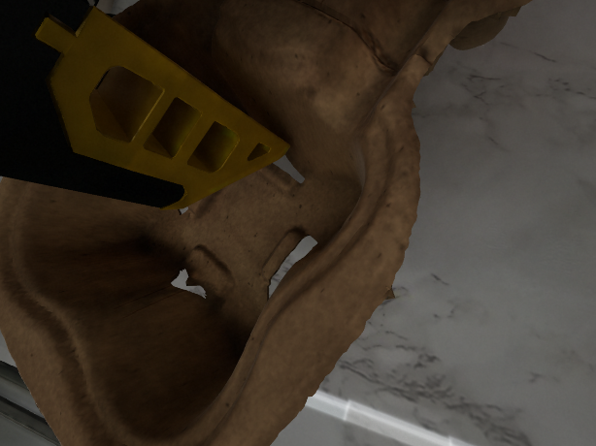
estimated depth of the surface at (527,303) (inches):
6.4
depth at the surface at (437,116) (inches):
7.1
range to the surface at (436,47) (inches):
2.6
the surface at (164,405) depth estimate (inches):
3.5
the surface at (115,275) range from camera (inches):
4.4
depth at the surface at (186,137) (inches):
2.8
